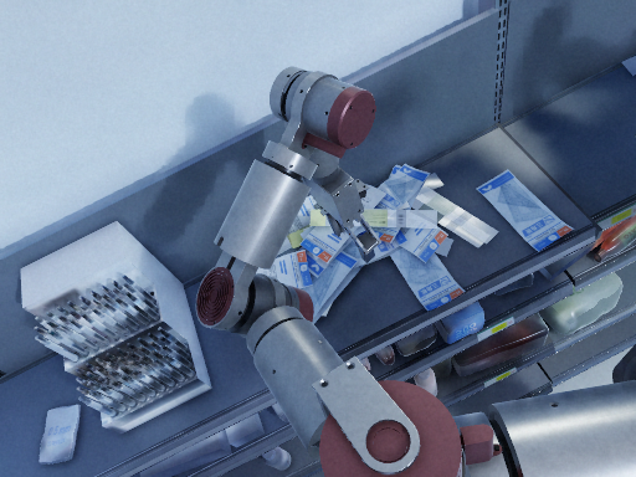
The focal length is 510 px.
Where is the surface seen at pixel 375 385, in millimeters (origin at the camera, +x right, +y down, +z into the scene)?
(41, 105, 363)

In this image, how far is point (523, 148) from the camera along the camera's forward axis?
106.0cm

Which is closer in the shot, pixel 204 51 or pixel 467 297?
pixel 204 51

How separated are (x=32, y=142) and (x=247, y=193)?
46.4cm

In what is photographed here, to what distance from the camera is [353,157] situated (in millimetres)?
1010

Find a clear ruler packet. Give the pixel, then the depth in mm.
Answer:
(458,215), 1004 mm

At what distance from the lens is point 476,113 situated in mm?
1058

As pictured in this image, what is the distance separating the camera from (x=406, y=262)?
0.974m

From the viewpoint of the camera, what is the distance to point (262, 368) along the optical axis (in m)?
0.547

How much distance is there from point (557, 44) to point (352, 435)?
3.104ft

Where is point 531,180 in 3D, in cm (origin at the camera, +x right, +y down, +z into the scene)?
(42.3, -11.5, 101.1)

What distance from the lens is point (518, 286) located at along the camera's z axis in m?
1.117

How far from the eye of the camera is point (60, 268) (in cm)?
86.2

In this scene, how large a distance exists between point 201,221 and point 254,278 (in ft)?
1.350

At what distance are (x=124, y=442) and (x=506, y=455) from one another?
0.786 m

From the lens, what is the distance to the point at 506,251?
37.19 inches

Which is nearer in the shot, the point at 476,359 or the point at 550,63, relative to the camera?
the point at 550,63

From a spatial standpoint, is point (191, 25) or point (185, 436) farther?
point (185, 436)
